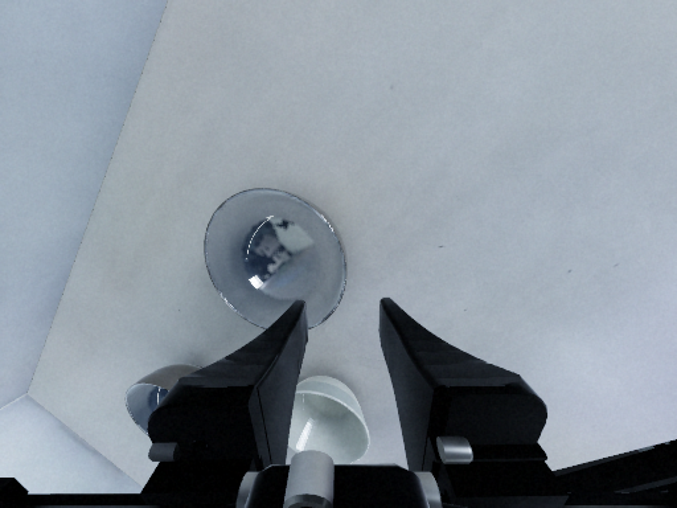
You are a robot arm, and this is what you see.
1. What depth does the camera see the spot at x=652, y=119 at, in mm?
163
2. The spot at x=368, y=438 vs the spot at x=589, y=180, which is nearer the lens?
spot at x=589, y=180
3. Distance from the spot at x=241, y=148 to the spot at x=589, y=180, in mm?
333
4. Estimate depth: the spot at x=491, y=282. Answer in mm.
225
